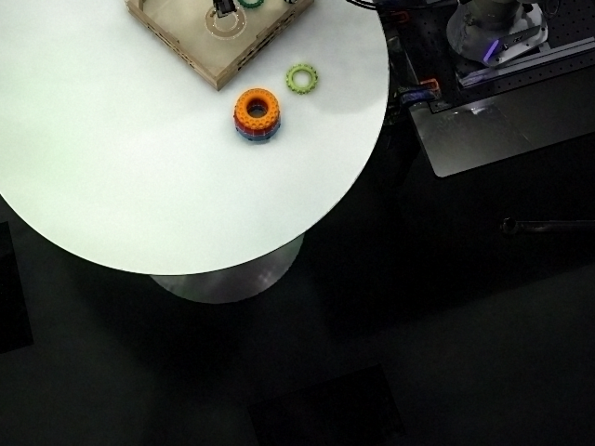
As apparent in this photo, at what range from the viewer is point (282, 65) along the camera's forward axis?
71.24 inches

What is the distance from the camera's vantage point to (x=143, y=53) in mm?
1816

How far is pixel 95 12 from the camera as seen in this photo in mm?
1845

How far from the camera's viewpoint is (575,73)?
6.360 ft

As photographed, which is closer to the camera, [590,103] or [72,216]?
[72,216]

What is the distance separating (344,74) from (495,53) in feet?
1.146

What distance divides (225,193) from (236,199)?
0.026 m

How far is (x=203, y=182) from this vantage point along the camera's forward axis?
5.679ft

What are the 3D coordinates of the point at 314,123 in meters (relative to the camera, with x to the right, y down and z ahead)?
(0.036, -0.211, 1.771)

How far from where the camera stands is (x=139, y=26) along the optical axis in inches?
72.25

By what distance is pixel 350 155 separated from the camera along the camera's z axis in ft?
5.742

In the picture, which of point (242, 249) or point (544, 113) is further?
point (544, 113)

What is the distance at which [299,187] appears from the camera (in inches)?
68.08

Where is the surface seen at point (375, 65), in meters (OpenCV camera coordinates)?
(0.167, -0.340, 1.811)

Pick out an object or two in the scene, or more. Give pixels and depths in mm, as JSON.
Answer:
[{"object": "orange ring", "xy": [241, 111], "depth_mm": 1692}, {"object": "light green ring", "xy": [297, 89], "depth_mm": 1781}, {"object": "clear ring", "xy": [218, 34], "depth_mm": 1650}]

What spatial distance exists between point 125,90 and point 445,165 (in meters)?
0.719

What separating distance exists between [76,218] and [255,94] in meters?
0.445
